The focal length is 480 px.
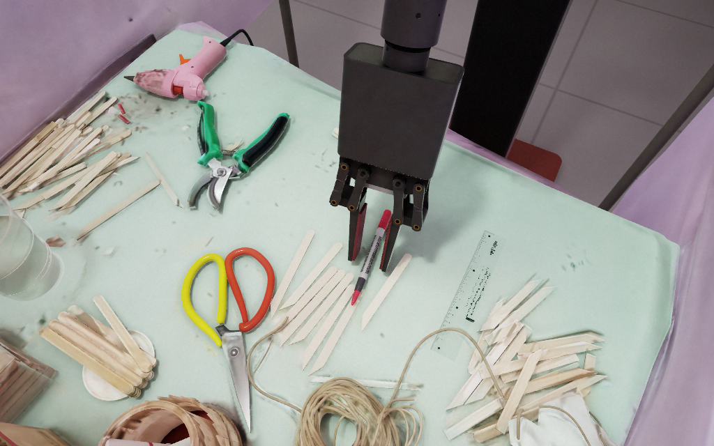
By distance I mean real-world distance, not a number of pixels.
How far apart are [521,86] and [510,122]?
0.348ft

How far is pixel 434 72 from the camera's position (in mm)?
381

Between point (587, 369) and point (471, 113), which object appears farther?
point (471, 113)

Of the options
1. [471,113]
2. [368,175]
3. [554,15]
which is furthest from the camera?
[471,113]

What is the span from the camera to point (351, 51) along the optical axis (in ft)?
1.300

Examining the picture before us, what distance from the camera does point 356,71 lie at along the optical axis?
0.386 meters

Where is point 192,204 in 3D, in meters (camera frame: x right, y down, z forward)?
(-0.202, -0.023, 0.582)

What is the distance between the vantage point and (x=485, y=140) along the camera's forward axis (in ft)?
3.848

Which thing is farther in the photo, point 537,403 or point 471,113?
point 471,113

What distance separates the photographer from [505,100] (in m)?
1.045

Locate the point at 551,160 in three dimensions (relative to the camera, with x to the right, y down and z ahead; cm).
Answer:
(61.6, -19.7, 150.7)

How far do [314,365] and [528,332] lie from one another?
0.745ft

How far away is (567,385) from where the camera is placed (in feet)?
1.559

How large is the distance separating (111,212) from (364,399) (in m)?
0.380

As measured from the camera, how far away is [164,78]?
2.167 feet

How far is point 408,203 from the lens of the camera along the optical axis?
0.488 metres

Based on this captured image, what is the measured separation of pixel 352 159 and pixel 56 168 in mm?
416
